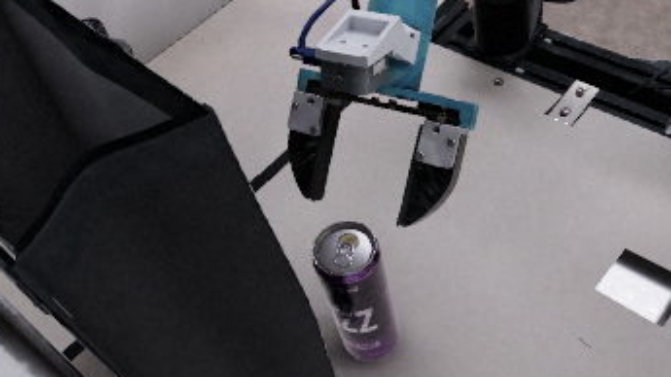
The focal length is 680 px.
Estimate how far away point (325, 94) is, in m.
0.602
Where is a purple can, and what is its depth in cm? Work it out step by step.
Position in the image: (354, 255)
Opposite edges: (327, 302), (386, 279)
Size in pixels = sqrt((386 - 327)**2 + (302 - 279)**2) = 63 px
Real size ~ 5.4 cm
Depth = focal length * real size / size in pixels = 680 * 5.4 / 63 = 58.3 cm
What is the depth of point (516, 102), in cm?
84.7
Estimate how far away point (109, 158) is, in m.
0.302
